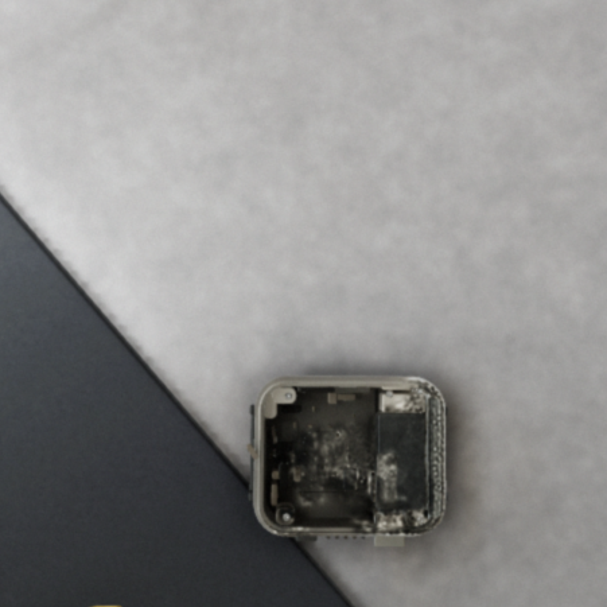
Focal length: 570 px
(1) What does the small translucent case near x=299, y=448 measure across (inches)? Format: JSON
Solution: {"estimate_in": 1.7}
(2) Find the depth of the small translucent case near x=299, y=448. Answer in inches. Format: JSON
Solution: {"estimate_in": 5.4}
